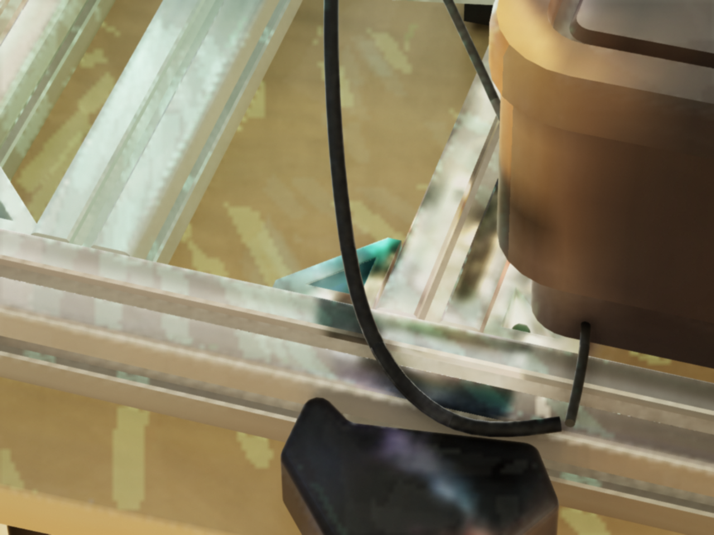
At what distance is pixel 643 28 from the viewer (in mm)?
839

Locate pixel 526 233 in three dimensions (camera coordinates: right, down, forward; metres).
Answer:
(0.054, -0.011, 0.880)

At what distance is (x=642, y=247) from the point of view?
0.864 meters

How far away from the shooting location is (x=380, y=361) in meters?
0.907

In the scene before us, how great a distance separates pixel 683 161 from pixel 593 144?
2.8 cm

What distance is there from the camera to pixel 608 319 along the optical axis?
909 mm

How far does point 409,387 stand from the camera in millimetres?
901

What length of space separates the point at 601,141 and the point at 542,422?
0.348 ft

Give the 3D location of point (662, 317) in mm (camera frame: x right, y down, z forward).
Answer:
(100, 16, 900)

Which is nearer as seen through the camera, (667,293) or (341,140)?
(667,293)

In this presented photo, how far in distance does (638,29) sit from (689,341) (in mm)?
119

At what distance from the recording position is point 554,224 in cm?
86.9

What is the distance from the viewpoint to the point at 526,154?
85.6 cm

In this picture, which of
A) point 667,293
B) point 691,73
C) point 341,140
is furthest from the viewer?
point 341,140

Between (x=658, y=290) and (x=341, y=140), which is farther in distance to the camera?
(x=341, y=140)

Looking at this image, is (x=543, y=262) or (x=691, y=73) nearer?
(x=691, y=73)

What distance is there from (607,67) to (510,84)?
0.032 meters

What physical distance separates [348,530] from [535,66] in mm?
164

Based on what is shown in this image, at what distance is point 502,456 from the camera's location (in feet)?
2.959

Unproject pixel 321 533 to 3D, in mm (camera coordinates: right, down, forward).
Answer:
(-11, 85, 885)

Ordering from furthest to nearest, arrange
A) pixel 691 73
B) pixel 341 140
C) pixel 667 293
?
pixel 341 140, pixel 667 293, pixel 691 73

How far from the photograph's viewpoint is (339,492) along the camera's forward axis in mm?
892

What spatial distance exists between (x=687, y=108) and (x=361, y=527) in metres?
0.175
